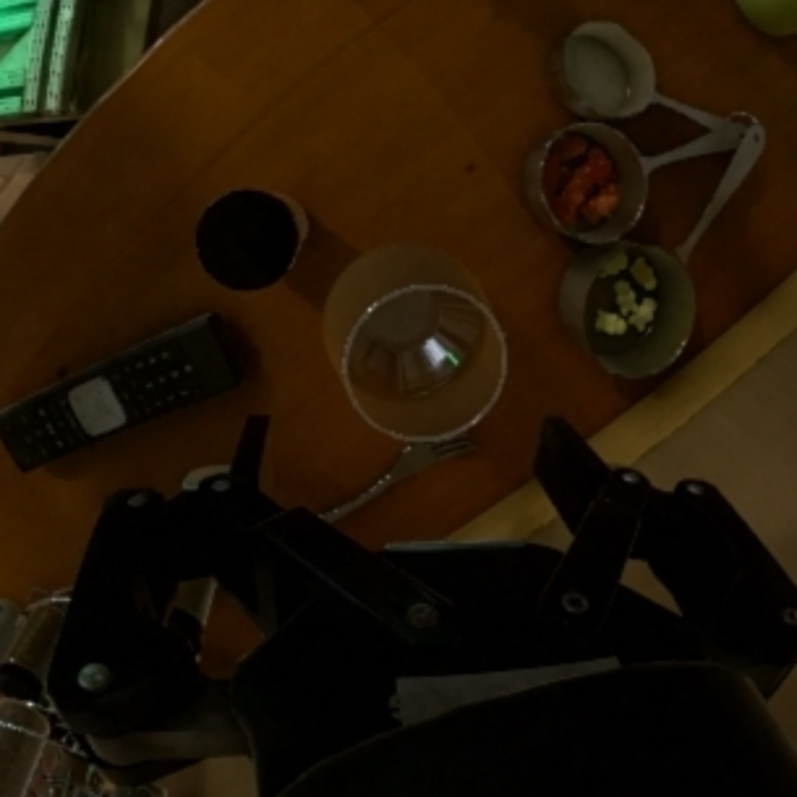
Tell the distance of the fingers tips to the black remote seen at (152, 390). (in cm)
around 19.3 centimeters
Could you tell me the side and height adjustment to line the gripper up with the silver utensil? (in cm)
3.0 centimeters to the right, then 9.8 centimeters down
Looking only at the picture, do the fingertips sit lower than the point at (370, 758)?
no
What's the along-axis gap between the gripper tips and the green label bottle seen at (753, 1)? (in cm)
around 13.1 centimeters
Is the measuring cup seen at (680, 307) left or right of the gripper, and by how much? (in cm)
20.2 centimeters to the right
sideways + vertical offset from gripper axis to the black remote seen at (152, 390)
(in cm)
13.2 centimeters to the left, then 3.8 centimeters down
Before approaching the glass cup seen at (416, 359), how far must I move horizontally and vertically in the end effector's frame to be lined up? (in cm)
3.0 centimeters to the right, then 2.5 centimeters down
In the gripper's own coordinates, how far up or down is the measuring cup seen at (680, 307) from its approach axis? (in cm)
2.1 centimeters up
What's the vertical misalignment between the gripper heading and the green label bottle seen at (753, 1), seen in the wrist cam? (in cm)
25.3 centimeters up
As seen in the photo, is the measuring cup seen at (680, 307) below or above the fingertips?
above
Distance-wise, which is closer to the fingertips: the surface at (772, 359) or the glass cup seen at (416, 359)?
the glass cup seen at (416, 359)
